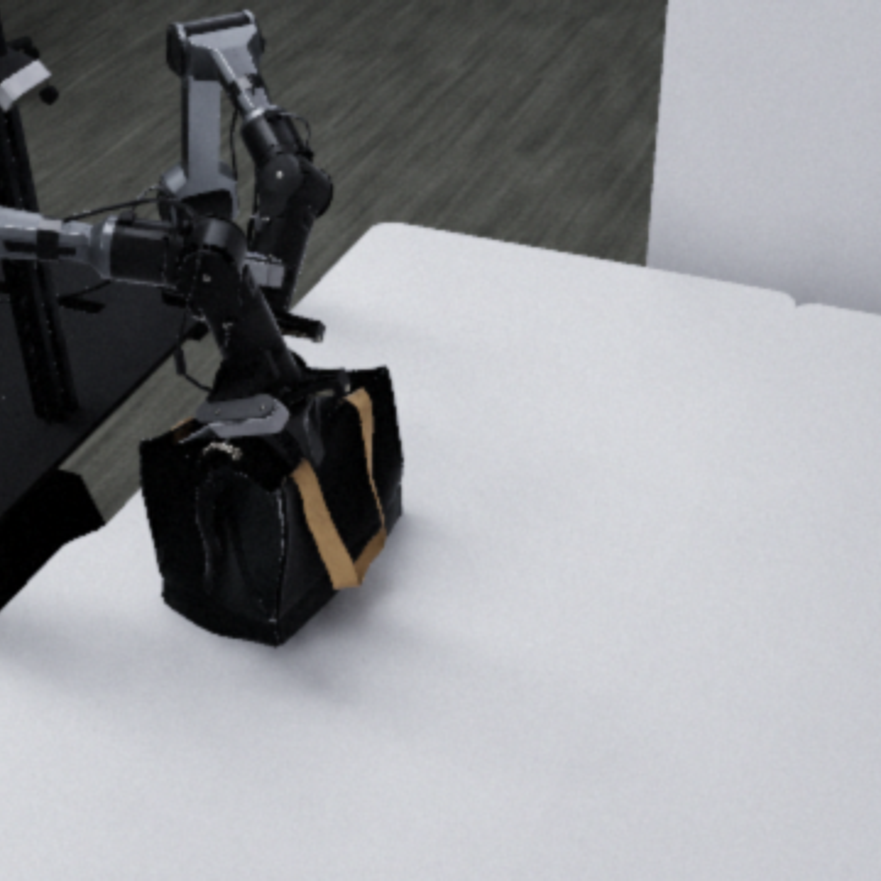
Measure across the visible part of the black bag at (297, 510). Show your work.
Physical size ≈ 27.6 cm
Endpoints: (151, 540), (401, 490)
Apparent size = √((401 - 151)² + (540 - 490)²) = 255 px
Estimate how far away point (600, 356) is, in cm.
177.6
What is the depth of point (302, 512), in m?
1.37
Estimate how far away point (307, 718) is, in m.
1.35
